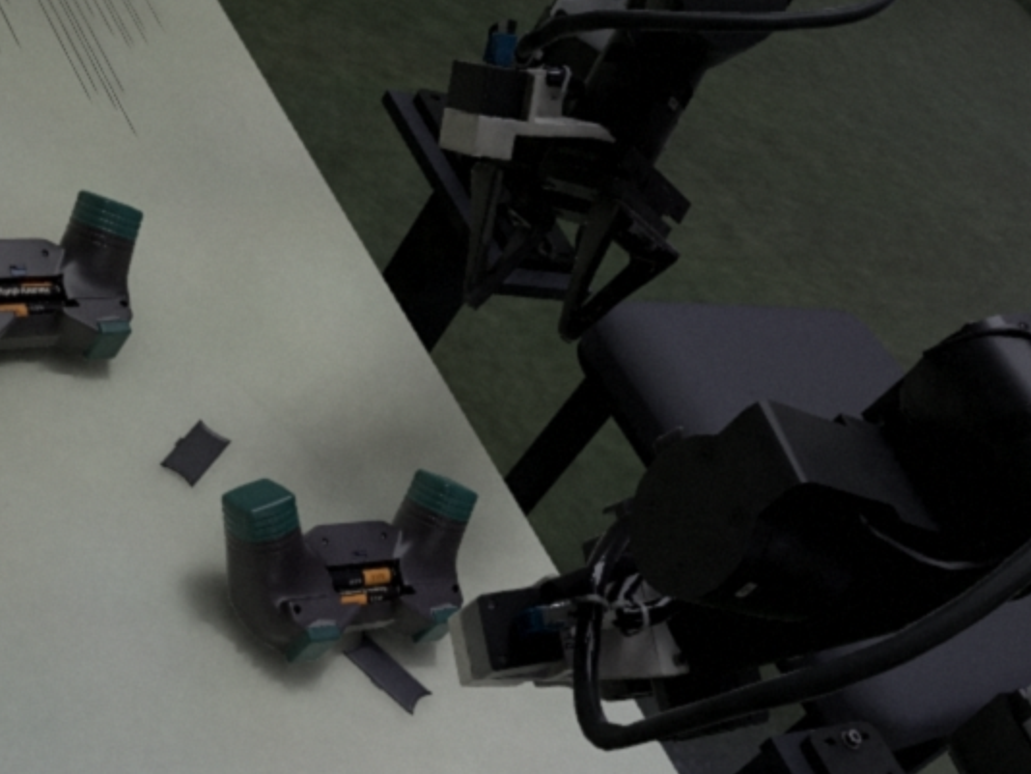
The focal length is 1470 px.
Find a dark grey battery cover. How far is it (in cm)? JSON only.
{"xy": [375, 670], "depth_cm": 79.6}
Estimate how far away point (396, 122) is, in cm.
119.1
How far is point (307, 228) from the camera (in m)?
1.036
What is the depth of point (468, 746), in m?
0.798
